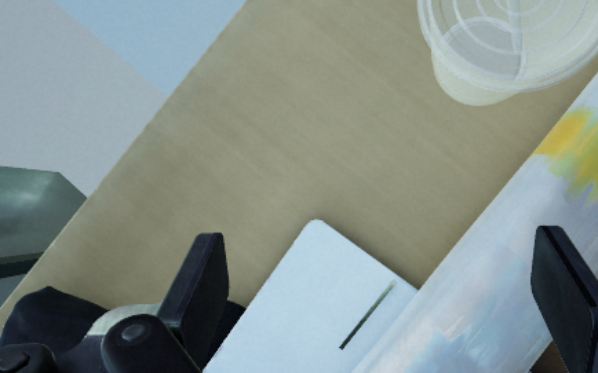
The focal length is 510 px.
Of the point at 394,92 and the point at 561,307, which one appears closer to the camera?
the point at 561,307

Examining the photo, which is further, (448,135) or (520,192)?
(448,135)

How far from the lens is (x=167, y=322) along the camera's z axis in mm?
109

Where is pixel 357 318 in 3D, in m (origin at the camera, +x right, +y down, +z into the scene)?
(0.040, 0.090, 0.348)

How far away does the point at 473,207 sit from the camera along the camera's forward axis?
34.7 centimetres

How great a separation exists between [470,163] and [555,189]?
3.31 inches

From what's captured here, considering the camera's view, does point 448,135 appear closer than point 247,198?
Yes

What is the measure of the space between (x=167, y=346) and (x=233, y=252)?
0.925ft

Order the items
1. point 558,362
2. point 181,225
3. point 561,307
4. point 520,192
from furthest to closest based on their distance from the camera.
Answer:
point 181,225 > point 558,362 > point 520,192 > point 561,307

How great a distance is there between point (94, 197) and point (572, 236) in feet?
1.082

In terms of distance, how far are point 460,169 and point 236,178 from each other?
16.2cm

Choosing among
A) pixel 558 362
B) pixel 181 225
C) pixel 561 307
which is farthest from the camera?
pixel 181 225

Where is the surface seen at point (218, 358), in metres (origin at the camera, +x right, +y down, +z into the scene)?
(-0.054, 0.118, 0.363)

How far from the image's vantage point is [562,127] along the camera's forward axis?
287 millimetres

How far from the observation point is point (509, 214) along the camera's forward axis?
0.914 feet

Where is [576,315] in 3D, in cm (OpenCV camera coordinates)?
(6.2, 2.9, 10.8)

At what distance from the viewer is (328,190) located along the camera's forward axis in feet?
1.204

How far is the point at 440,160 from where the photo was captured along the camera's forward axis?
1.157 feet

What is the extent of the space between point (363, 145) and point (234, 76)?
4.27 inches

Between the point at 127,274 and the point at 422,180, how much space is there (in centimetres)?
22.6

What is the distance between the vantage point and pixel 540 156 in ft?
0.941

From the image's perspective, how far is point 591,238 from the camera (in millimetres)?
263

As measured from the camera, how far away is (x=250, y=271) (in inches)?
14.80
